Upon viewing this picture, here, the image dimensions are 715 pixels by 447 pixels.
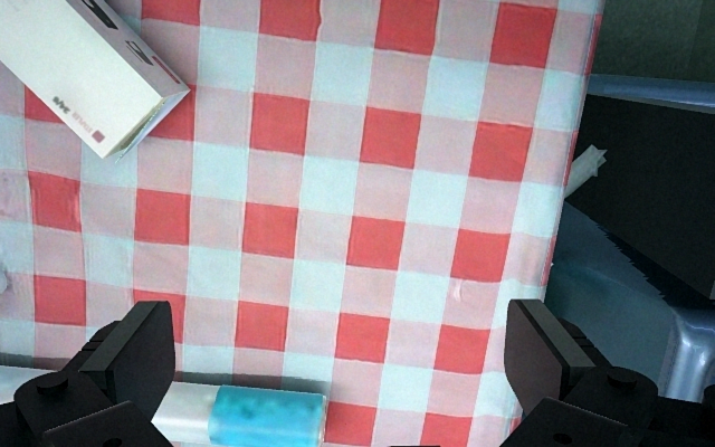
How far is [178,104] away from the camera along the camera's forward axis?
1.357 feet

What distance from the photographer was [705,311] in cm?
53.4

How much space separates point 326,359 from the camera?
18.54 inches

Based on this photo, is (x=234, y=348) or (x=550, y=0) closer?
(x=550, y=0)

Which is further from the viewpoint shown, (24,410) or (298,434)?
(298,434)

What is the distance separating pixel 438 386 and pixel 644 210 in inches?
10.92

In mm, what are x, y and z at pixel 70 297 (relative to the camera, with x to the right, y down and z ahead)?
(-224, 58, 456)

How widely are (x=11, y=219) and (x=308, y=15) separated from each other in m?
0.269

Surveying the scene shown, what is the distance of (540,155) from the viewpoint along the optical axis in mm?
425

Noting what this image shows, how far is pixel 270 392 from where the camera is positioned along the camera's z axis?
1.500ft

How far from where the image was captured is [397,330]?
1.521 ft

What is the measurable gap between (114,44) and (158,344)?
0.277m

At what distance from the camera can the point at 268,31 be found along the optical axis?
403mm

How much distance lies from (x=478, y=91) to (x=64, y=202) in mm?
314

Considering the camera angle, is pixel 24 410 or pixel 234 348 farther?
pixel 234 348

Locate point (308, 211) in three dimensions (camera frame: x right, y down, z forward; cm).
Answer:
(-3.6, -0.9, 43.7)

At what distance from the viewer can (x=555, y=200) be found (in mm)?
435
